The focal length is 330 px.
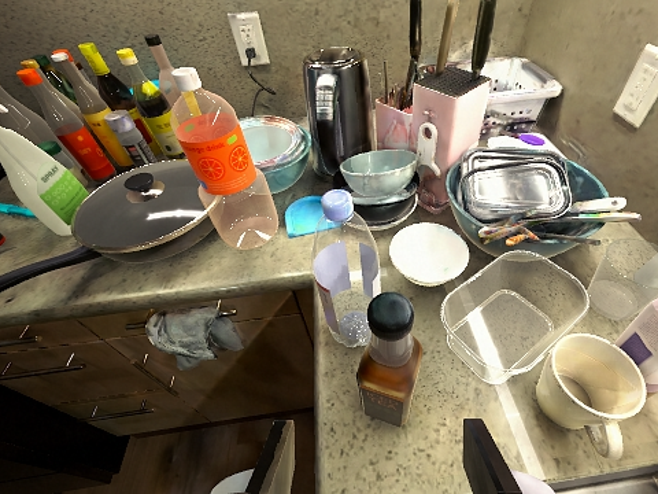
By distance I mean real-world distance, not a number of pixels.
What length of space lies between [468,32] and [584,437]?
3.110ft

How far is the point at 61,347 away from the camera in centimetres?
78.4

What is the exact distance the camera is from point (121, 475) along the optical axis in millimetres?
1214

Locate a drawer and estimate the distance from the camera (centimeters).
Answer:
(39,371), 78.4 centimeters

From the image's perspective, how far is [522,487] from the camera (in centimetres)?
9.7

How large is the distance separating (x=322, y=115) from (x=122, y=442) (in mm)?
1324

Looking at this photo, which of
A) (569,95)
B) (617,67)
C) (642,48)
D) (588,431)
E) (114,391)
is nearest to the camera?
(588,431)

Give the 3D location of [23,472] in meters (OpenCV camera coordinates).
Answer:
(-0.786, 0.591, 0.976)

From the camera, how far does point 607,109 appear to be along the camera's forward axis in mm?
591

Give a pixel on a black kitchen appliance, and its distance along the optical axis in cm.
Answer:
(335, 139), 62.5 cm

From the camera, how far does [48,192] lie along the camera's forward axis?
0.697 metres

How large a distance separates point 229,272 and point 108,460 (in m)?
1.008

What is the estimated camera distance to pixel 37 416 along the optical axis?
0.969 metres

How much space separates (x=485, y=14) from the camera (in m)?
0.438

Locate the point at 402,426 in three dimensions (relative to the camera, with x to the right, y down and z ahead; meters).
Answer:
(0.095, 0.225, 0.408)

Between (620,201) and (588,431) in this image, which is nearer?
(588,431)

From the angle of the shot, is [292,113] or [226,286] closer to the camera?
[226,286]

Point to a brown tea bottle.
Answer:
[399, 364]

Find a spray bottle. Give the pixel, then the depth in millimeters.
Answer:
(34, 170), 679 millimeters

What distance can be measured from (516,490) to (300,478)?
123.4 centimetres

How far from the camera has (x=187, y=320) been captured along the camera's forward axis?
0.656m
